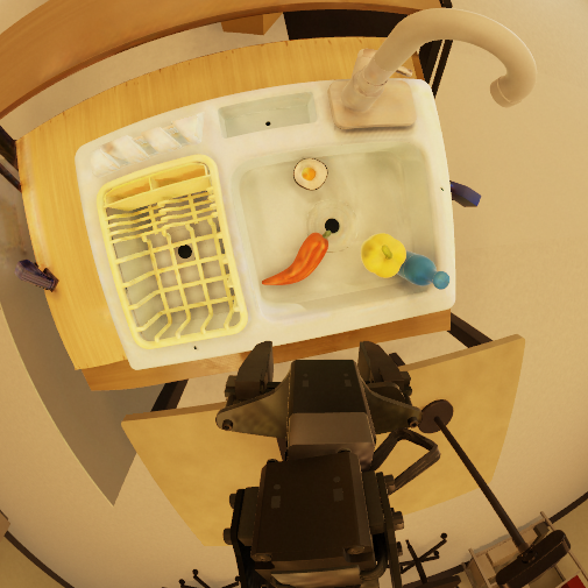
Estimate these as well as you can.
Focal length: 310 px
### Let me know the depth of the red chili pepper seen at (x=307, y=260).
The depth is 0.337 metres.

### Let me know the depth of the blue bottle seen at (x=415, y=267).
The depth is 0.302 metres.

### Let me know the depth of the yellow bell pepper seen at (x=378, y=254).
The depth is 0.301 metres.

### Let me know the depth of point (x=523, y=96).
The depth is 0.126 metres.

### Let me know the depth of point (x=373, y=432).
The depth is 0.087 metres.

